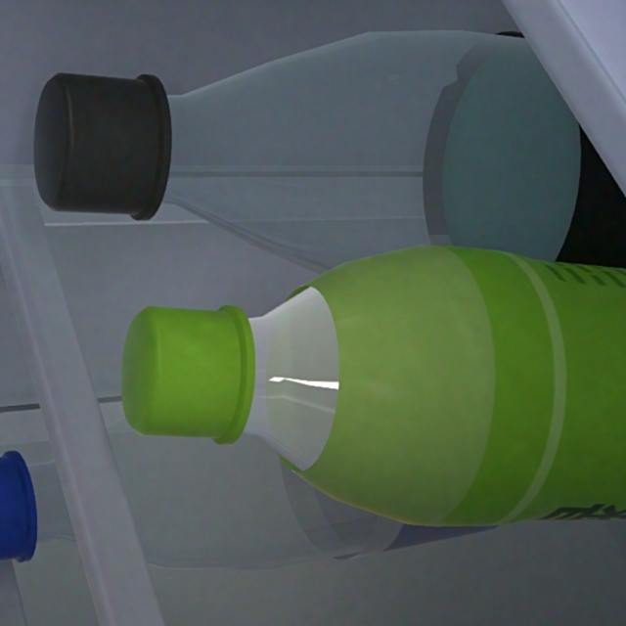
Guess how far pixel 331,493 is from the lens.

0.305 metres

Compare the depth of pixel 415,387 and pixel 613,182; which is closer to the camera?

Pixel 415,387

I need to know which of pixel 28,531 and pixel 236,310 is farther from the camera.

Pixel 28,531

